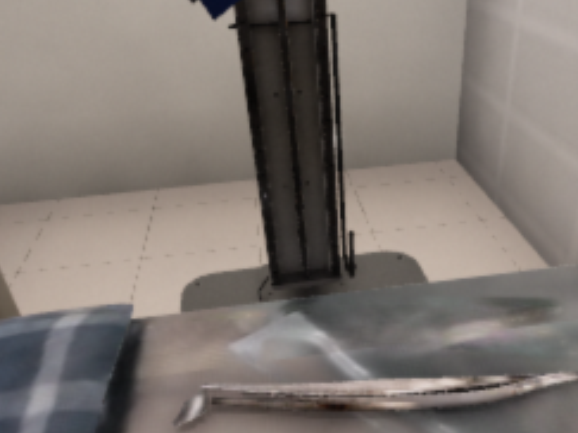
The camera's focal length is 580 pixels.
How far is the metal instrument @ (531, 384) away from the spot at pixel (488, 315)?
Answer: 4.2cm
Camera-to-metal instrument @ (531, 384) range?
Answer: 18.0cm
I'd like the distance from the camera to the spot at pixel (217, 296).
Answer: 122.4cm
